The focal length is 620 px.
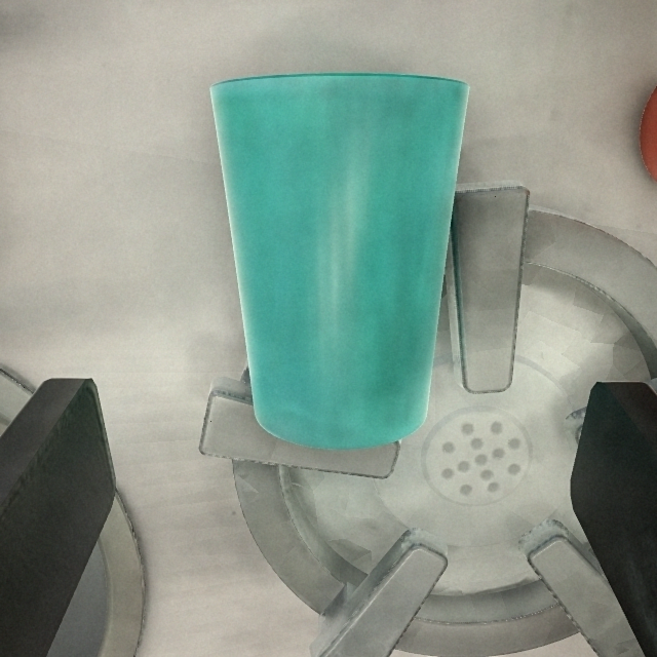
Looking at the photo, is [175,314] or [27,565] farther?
[175,314]

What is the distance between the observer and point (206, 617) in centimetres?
19.2

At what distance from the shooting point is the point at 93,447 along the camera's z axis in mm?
84

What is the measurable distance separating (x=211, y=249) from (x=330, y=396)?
6.4 centimetres

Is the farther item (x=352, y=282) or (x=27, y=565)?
(x=352, y=282)

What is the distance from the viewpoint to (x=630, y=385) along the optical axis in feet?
0.261

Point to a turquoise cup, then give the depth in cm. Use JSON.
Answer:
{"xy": [335, 165], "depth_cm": 10.0}

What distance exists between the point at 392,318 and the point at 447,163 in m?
0.029

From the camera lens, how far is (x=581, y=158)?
15.4cm

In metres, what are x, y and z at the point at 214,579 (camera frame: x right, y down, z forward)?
(-0.035, 0.076, 0.188)

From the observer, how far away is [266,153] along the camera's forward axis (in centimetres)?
10.3

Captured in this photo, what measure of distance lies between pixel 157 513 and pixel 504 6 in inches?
6.40

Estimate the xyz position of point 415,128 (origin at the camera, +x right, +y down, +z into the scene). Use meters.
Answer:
(0.014, -0.032, 0.101)

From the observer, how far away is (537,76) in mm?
148

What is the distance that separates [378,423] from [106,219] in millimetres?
90

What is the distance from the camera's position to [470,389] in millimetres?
145

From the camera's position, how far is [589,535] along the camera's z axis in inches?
3.33
